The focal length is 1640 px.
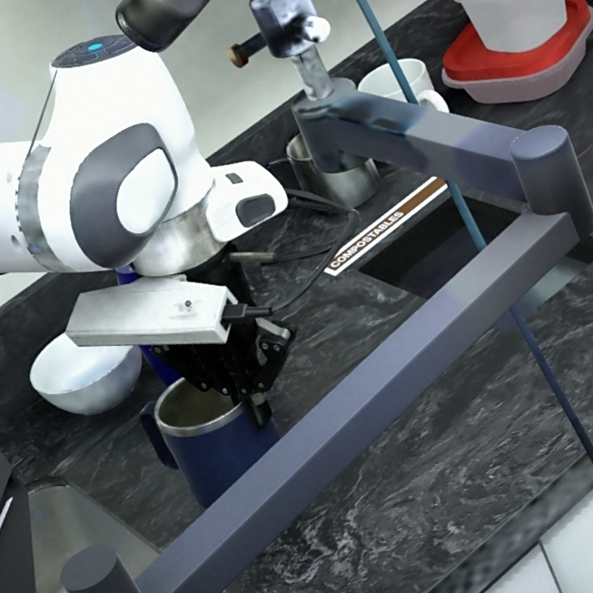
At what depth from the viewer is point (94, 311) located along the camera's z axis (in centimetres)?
123.2

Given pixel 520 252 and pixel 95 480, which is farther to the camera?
pixel 95 480

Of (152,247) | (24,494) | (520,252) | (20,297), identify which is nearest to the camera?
(520,252)

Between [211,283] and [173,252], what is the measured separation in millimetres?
44

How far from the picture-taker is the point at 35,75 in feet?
5.377

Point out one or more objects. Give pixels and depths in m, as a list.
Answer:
- red lidded plastic container [554,68]: 1.771 m

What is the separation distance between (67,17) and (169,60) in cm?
12.8

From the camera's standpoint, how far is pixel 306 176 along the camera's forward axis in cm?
176.3

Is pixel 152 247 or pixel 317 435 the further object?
pixel 152 247

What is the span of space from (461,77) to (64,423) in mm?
585

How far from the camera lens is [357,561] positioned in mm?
1318

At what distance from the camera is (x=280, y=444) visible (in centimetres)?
64.3

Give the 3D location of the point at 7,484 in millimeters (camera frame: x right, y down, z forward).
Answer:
(-142, 93, 805)

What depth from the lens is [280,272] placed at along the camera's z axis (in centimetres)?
173.1

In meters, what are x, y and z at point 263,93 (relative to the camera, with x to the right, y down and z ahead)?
(-0.036, -0.223, 1.798)

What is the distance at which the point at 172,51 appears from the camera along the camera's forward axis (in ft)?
5.645

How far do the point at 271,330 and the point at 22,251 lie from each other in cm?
23.4

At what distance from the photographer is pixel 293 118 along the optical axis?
1.809 m
